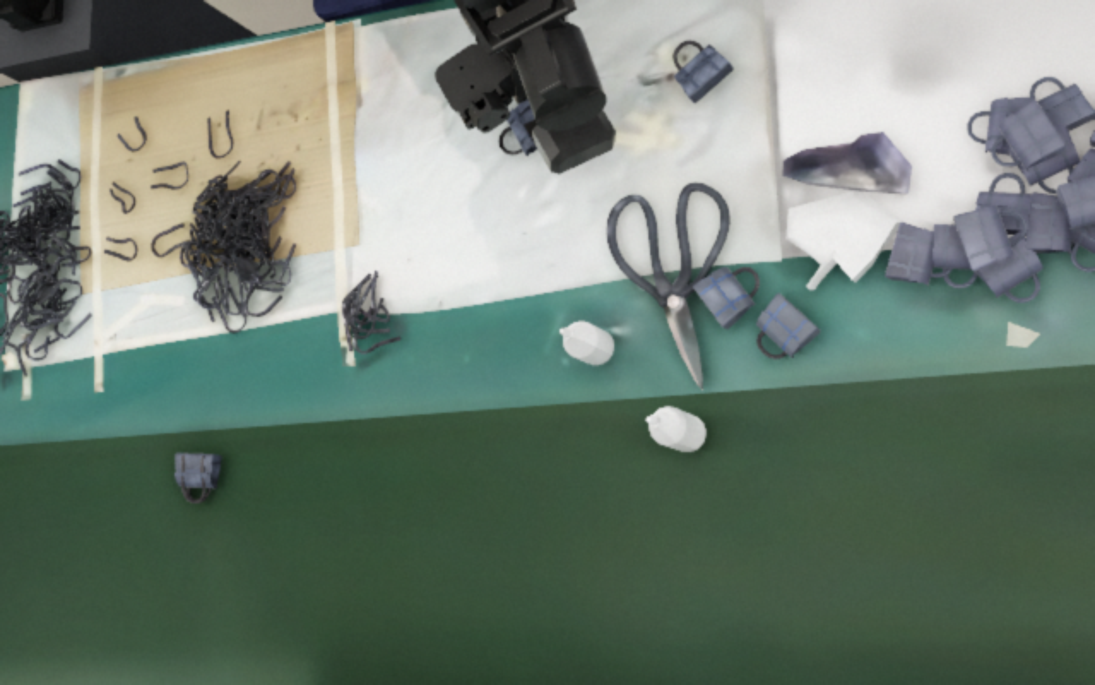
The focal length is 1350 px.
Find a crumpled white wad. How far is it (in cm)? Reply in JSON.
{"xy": [830, 220], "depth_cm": 111.3}
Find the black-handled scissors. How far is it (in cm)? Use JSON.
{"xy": [669, 291], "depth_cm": 116.1}
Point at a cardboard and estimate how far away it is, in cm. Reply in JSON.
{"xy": [259, 107], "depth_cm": 138.1}
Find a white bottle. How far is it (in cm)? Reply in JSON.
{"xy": [676, 432], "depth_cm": 107.9}
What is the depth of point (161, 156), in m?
1.420
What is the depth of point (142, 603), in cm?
133.5
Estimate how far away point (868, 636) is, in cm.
106.0
